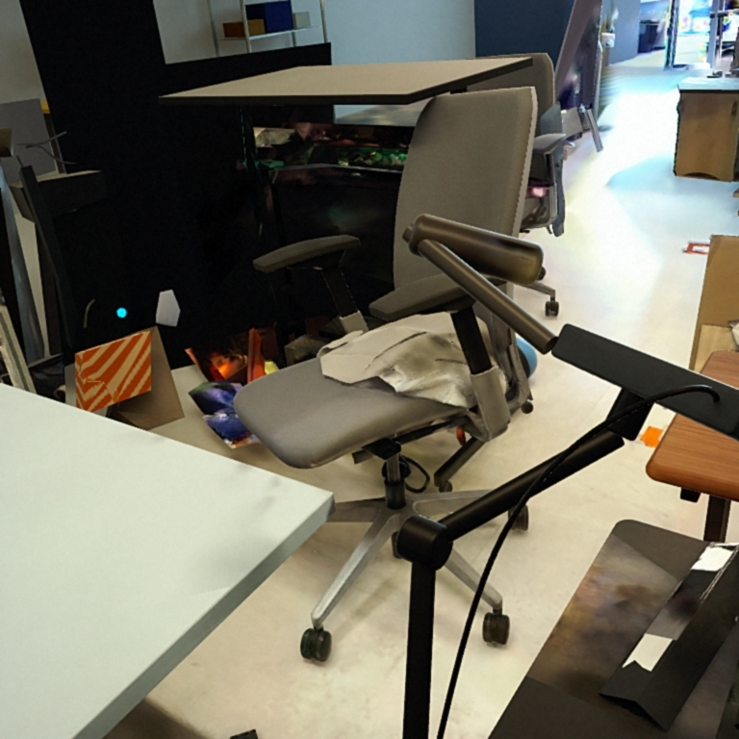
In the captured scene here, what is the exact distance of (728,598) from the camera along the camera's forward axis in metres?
0.733

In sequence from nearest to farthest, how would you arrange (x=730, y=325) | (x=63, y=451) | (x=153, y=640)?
(x=153, y=640)
(x=63, y=451)
(x=730, y=325)

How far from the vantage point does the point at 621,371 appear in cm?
56.5

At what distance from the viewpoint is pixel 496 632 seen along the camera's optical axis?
1609 millimetres

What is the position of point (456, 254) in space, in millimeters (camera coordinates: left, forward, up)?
(-73, 642, 97)

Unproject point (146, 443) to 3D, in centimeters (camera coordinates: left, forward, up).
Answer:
(26.3, 90.1, -8.7)

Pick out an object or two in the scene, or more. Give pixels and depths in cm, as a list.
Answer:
- grey chair [458,169]: 162.6 cm
- long black angled strip [690,646]: 68.4 cm

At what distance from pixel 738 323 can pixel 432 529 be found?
0.807 m

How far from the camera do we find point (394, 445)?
1.419 metres

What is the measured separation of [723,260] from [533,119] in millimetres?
449

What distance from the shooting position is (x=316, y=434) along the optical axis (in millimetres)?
1400

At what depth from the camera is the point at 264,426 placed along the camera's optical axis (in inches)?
59.31

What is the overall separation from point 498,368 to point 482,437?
5.60 inches

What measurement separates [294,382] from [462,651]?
3.738ft

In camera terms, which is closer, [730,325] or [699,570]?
[699,570]

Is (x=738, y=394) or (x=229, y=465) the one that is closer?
(x=738, y=394)

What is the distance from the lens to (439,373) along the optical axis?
1486mm

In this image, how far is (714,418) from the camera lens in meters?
0.497
